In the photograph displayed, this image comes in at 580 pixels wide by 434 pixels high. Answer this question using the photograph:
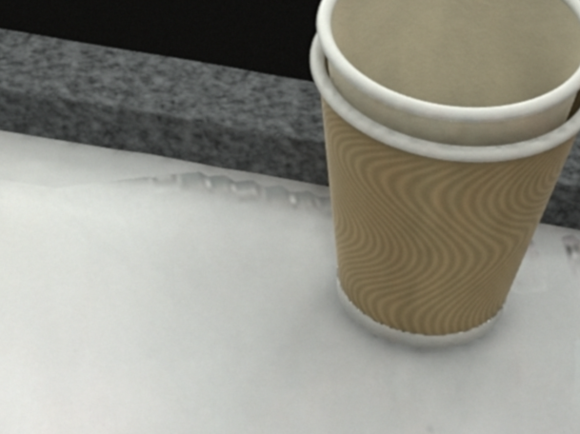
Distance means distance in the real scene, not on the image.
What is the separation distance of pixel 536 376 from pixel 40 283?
156mm

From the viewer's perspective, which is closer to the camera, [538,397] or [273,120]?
[538,397]

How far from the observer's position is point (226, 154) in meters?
0.717

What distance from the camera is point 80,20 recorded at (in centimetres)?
202.8

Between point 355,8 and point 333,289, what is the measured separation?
9.4 cm

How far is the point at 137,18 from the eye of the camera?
6.686 ft

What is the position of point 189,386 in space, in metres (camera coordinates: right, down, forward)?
(-0.030, 0.051, 0.641)

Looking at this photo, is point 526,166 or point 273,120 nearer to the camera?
point 526,166

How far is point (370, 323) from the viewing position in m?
0.662

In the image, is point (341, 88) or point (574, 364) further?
point (574, 364)

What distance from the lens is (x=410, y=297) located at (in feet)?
2.115

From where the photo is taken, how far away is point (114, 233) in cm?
69.2

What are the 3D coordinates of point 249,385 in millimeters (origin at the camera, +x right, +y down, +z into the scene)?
(-12, 50, 643)

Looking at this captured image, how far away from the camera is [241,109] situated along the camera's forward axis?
71.7 centimetres

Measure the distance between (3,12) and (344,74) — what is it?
146.7cm

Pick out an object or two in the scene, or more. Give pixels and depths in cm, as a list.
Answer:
- beige paper cup [410, 268]: 63.5 cm

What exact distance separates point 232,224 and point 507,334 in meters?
0.097

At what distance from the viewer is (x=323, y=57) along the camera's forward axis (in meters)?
0.622
